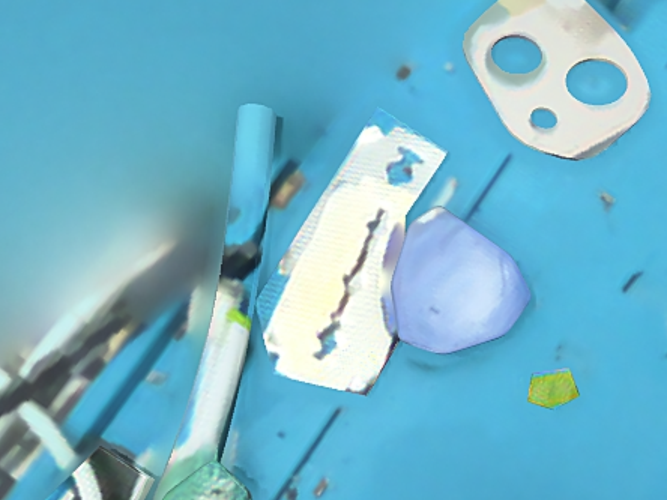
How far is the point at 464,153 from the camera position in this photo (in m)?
0.211

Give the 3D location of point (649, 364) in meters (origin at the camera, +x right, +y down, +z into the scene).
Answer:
(0.063, 0.023, 0.196)

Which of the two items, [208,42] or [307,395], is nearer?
[307,395]

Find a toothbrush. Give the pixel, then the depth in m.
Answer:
(194, 481), 0.183 m

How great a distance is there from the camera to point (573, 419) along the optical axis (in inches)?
7.61

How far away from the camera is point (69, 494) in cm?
18.9

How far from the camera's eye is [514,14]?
21.7 centimetres

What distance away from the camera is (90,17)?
0.737 feet

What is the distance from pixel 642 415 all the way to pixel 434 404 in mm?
41

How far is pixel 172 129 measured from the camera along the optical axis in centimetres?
21.6

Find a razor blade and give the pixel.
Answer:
(346, 243)

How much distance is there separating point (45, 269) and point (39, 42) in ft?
0.166

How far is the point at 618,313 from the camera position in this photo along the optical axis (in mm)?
199

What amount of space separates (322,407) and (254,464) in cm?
1.7

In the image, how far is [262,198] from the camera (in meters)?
0.204

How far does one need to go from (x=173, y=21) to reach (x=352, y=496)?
10.8 centimetres

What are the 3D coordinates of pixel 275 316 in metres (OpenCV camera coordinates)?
(-0.011, 0.013, 0.201)
